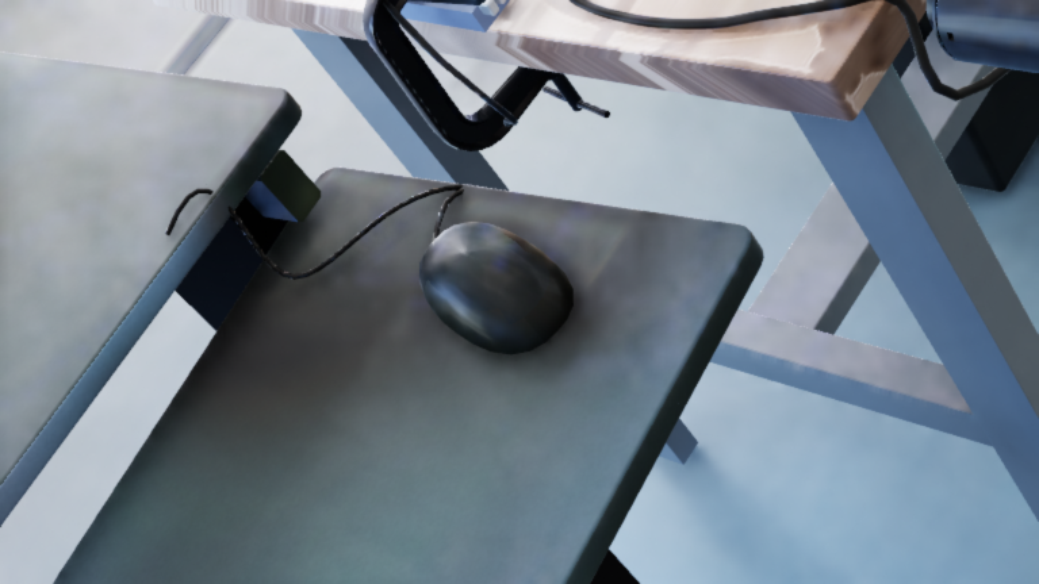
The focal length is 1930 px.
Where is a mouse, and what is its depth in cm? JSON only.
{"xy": [501, 277], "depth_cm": 104.1}
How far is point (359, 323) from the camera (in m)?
1.129
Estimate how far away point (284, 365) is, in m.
1.140
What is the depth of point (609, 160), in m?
2.538
